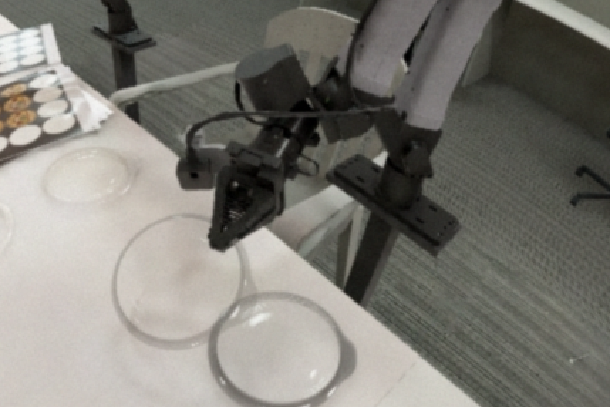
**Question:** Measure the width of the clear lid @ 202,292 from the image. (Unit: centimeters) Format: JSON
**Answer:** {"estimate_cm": 15.4}

